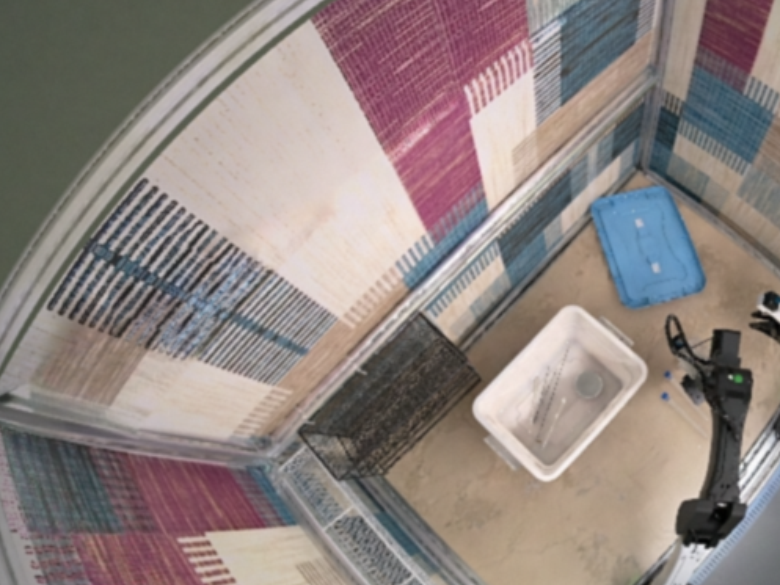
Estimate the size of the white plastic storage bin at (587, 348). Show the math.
Real size ≈ 37.7 cm
Edges: (499, 455), (619, 330)
Apparent size = √((619 − 499)² + (455 − 330)²) = 173 px
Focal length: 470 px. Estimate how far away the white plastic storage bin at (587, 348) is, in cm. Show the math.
Distance = focal length × real size / apparent size = 470 × 37.7 / 173 = 102.4 cm
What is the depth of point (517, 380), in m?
1.07
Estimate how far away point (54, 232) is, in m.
0.28
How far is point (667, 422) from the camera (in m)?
1.02
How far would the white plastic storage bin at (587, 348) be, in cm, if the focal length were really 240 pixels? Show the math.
Distance = focal length × real size / apparent size = 240 × 37.7 / 173 = 52.3 cm
